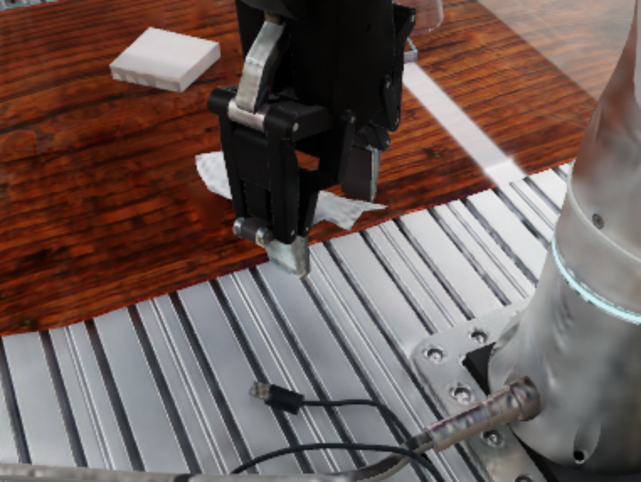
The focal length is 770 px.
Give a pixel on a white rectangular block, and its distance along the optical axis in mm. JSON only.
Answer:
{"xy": [182, 61], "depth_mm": 979}

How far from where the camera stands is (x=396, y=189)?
837 millimetres

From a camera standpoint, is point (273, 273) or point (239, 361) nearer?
point (239, 361)

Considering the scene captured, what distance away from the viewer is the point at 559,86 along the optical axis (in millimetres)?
970

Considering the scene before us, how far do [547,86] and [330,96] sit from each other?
0.717 metres

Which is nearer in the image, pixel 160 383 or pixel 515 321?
pixel 515 321

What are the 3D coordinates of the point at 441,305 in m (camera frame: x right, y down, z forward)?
(0.114, 0.061, 0.722)

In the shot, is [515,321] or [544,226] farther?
[544,226]

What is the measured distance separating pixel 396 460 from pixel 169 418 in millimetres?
202

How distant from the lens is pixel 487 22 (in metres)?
1.081

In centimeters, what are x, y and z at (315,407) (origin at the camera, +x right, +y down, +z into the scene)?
(-0.4, 14.0, 64.5)

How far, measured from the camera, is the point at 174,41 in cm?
101.3

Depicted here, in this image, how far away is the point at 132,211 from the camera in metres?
0.818

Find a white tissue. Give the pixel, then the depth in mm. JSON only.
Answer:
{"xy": [342, 213], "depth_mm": 402}

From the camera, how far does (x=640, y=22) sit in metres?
0.365

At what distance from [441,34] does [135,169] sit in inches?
18.23

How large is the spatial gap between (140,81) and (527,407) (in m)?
0.644

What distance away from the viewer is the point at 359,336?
698 mm

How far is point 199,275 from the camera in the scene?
0.752m
